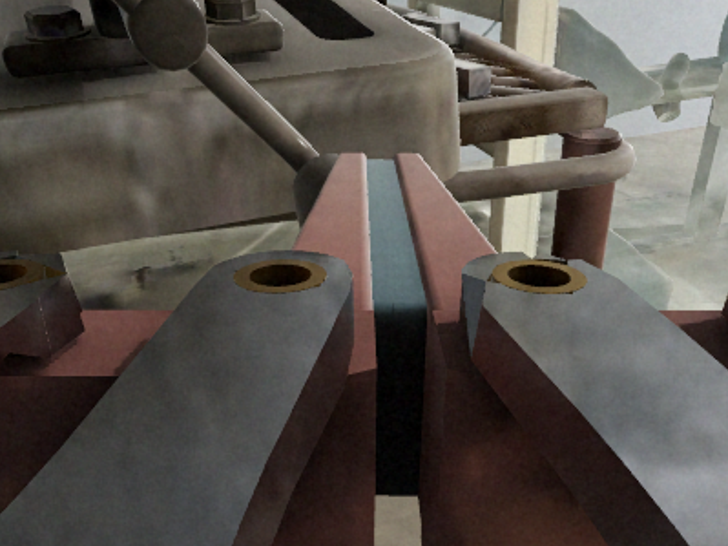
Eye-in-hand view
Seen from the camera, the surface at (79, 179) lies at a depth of 0.191 m.
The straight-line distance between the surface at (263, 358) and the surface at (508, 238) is 0.810 m.
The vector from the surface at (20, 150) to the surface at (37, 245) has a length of 0.028 m.
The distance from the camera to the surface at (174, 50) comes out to 0.145 m.
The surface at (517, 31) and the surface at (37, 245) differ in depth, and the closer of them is the surface at (37, 245).
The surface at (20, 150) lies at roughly 0.183 m from the camera.
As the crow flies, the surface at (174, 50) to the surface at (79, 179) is 0.064 m.
